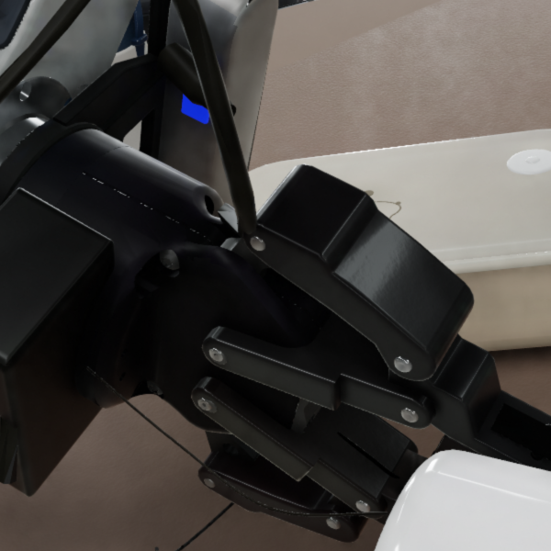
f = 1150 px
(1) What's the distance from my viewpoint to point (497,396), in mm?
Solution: Point (497,396) sits about 315 millimeters away.
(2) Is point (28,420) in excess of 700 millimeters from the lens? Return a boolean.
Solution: false
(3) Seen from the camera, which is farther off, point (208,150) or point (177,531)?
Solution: The farther one is point (177,531).
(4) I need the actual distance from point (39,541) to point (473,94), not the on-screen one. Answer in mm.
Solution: About 466 millimeters.
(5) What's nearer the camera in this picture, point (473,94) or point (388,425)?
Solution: Point (388,425), it seems.
